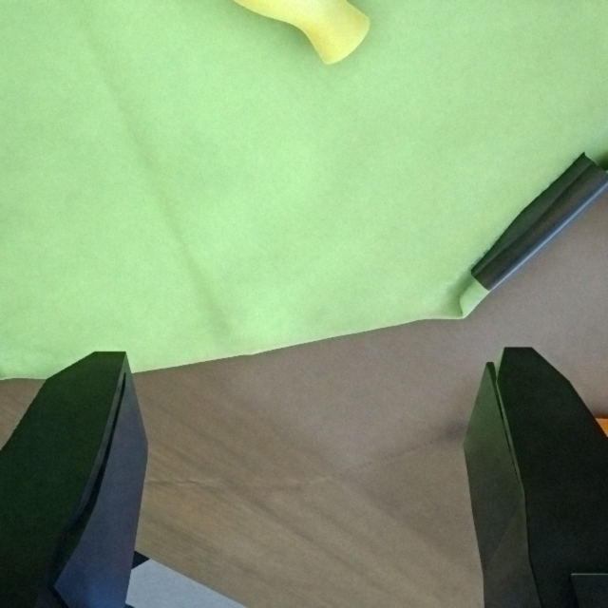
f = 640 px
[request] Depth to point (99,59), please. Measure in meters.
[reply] Approx. 0.171m.
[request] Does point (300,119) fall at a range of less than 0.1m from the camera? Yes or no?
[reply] No.
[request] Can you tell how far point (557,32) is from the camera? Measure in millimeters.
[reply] Approx. 172mm.
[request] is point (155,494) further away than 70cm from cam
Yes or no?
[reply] No.
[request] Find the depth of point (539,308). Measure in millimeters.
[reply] Approx. 233mm.
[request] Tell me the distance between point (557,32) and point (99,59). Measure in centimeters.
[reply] Approx. 12.2cm.
